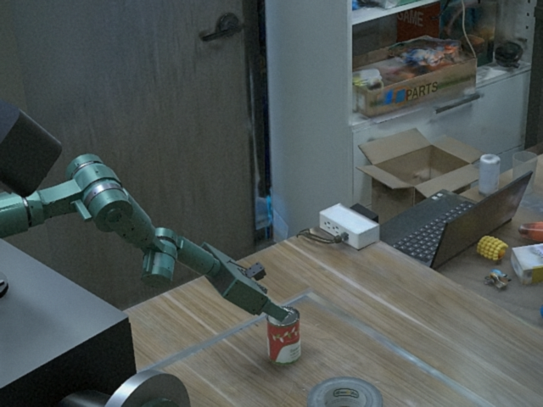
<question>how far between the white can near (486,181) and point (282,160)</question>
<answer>1.29 m</answer>
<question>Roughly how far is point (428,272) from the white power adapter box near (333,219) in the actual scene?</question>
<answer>0.27 m</answer>
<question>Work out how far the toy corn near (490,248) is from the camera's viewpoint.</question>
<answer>2.61 m</answer>
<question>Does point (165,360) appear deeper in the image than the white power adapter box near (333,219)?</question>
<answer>No</answer>
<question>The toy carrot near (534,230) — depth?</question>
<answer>2.68 m</answer>
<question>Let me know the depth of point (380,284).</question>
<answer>2.41 m</answer>
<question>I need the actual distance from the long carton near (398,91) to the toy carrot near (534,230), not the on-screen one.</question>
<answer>1.11 m</answer>
